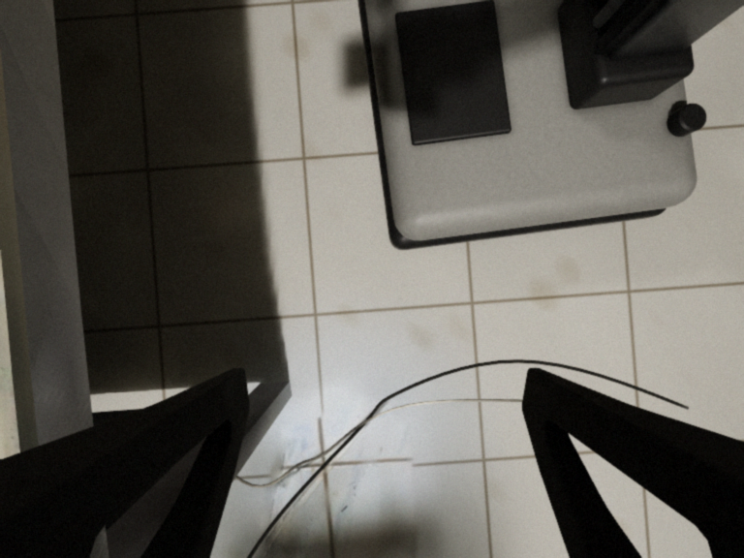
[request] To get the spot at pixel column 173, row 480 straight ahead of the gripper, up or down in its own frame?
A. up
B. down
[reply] B.
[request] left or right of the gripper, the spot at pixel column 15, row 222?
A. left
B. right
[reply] A.
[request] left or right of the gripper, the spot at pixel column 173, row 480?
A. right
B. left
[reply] B.
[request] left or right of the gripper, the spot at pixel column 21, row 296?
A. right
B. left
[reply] B.
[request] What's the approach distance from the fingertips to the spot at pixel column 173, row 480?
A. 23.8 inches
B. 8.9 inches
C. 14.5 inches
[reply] B.
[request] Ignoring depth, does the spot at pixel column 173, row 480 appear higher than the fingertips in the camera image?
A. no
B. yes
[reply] A.
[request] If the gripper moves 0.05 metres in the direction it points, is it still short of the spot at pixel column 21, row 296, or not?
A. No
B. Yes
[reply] B.
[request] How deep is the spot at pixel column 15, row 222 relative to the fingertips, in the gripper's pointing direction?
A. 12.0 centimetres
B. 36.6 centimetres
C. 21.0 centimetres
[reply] A.
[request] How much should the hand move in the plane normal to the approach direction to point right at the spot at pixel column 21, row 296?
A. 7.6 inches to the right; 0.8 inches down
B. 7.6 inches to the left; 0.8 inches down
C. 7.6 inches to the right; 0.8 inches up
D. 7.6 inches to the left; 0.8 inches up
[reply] B.
